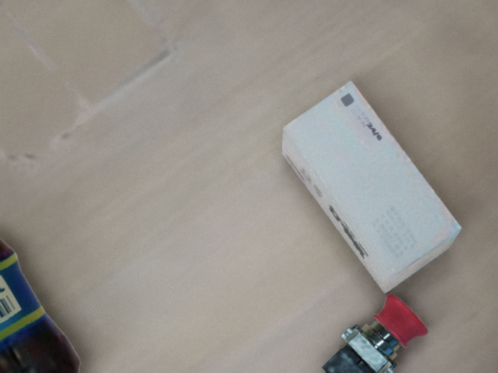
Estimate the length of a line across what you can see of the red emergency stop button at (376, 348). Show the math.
Physical span: about 3.8 cm
Edge pixels: (354, 326), (394, 367)
Span in pixels = sqrt((394 - 354)^2 + (367 - 326)^2) = 57 px
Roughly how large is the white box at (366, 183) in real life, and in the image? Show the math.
Physical span: about 13.1 cm
Edge pixels: (311, 107), (425, 264)
Span in pixels = sqrt((425 - 311)^2 + (264 - 107)^2) = 194 px
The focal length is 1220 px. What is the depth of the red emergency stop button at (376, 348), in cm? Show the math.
Distance = focal length * physical span / span in pixels = 1220 * 3.8 / 57 = 81.3 cm
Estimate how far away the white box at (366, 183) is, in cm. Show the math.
Distance = focal length * physical span / span in pixels = 1220 * 13.1 / 194 = 82.4 cm
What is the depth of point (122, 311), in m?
0.850
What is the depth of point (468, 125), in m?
0.883
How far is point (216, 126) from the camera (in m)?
0.886
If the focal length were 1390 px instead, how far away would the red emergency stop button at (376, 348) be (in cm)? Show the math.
Distance = focal length * physical span / span in pixels = 1390 * 3.8 / 57 = 92.7 cm
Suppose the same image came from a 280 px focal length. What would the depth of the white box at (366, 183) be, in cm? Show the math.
Distance = focal length * physical span / span in pixels = 280 * 13.1 / 194 = 18.9 cm
